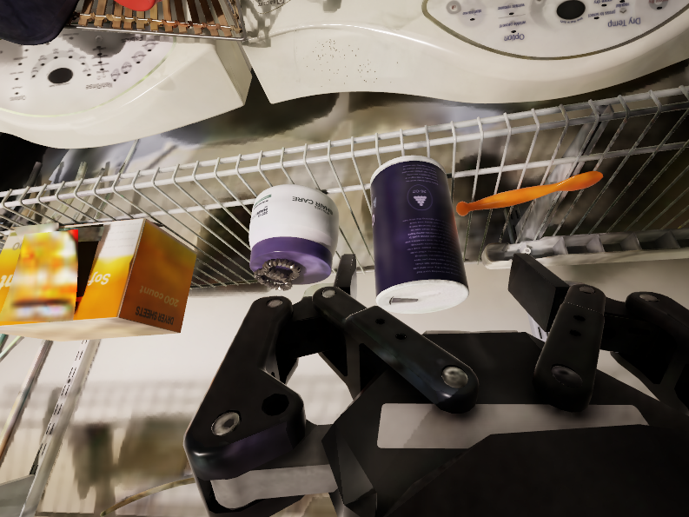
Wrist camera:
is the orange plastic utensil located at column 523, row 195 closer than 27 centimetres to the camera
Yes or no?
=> No.
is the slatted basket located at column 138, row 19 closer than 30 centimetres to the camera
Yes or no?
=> No.
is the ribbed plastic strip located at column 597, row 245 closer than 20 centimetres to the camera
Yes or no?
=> No.
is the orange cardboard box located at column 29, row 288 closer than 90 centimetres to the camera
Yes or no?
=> Yes.
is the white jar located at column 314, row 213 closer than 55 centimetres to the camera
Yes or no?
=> Yes.
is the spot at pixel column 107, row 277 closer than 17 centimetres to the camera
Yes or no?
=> No.
